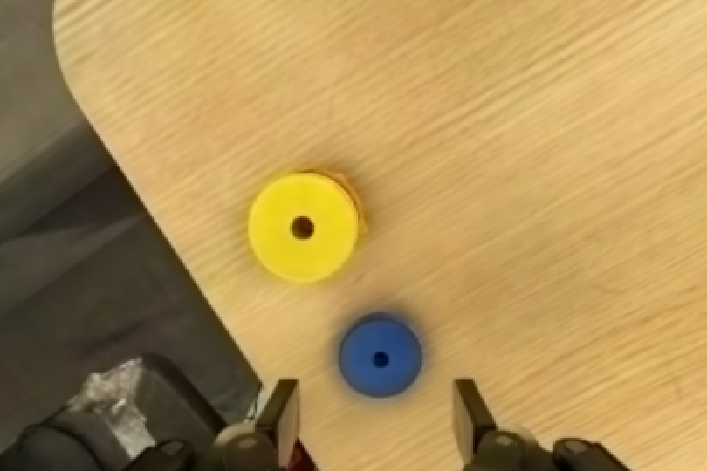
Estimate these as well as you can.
Can you estimate how wide the yellow disc @ (x=278, y=231) actually is? Give it in mm. Just the number. -> 36
For my lab report, what is the width of the blue disc @ (x=358, y=342)? Give it in mm. Just the number. -> 36
From where the camera stands, is the yellow disc @ (x=278, y=231) or the blue disc @ (x=358, y=342) closer? -> yellow disc
Using depth, how far is the blue disc @ (x=358, y=342) from the yellow disc @ (x=278, y=231)? Give it in mm. Just the number. -> 73
